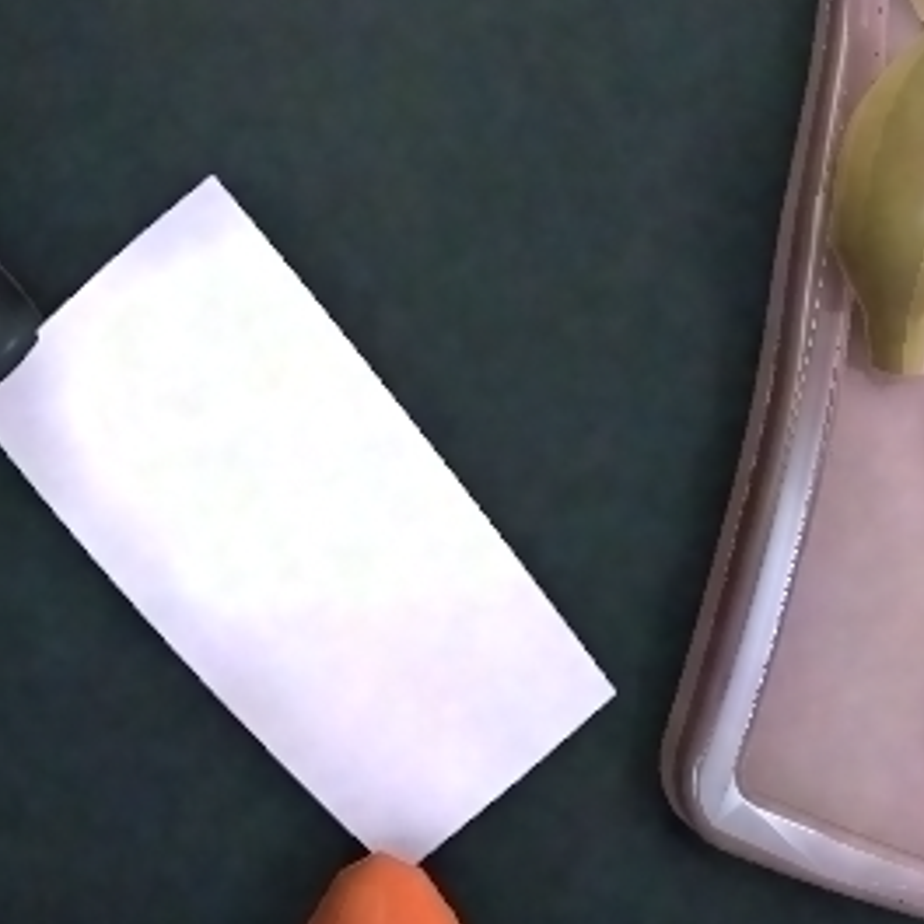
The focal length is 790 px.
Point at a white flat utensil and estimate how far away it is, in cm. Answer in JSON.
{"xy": [173, 460], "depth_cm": 11.3}
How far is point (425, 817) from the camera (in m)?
0.12
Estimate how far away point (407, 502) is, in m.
0.12
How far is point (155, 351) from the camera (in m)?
0.11
